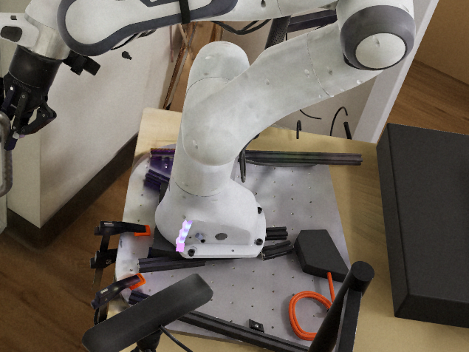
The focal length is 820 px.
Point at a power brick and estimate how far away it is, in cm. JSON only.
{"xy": [318, 256], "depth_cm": 163.8}
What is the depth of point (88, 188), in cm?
262.1
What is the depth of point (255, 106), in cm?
131.6
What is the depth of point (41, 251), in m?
2.531
